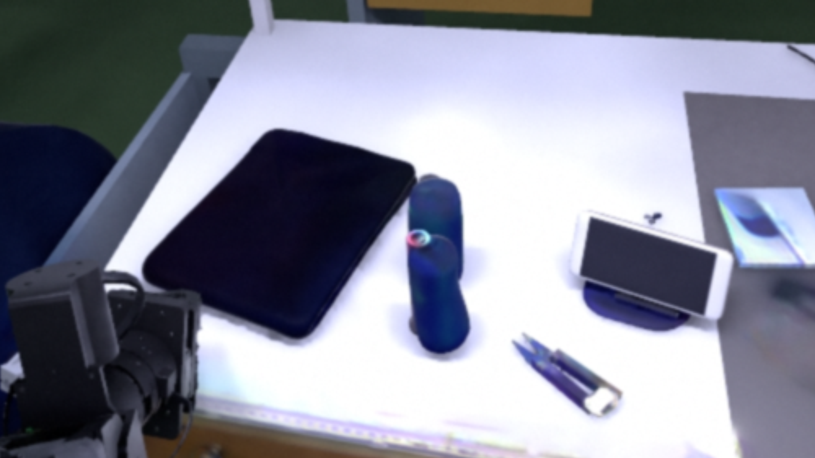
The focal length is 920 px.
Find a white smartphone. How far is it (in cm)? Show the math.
Position in the image: (698, 266)
Edge pixels: (572, 242), (728, 287)
Size in the image = √((728 − 572)² + (287 − 242)²) = 162 px
Physical size ≈ 12.4 cm
Distance = focal length × physical size / size in the image = 920 × 12.4 / 162 = 70.4 cm
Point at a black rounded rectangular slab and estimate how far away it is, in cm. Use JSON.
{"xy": [276, 263], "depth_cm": 81.7}
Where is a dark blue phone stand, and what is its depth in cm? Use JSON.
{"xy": [597, 300], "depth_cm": 77.0}
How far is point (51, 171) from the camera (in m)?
1.078
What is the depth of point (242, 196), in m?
0.896
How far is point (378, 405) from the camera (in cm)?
72.0
